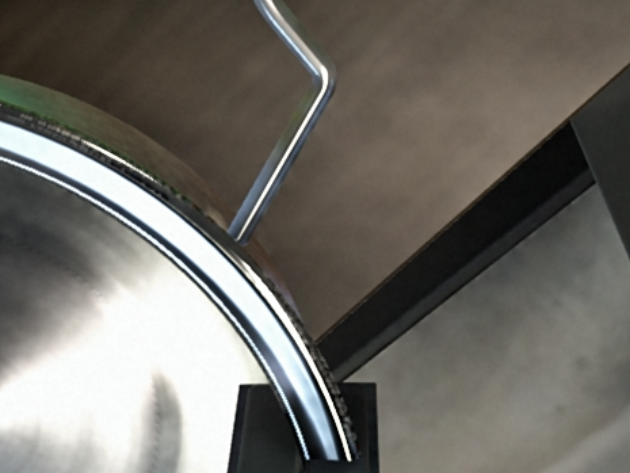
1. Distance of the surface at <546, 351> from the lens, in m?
1.01 m
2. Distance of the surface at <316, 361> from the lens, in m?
0.16 m
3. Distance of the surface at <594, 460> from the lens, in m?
1.03 m
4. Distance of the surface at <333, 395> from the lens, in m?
0.16 m
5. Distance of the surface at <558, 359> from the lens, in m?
1.01 m
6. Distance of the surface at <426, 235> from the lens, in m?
0.21 m
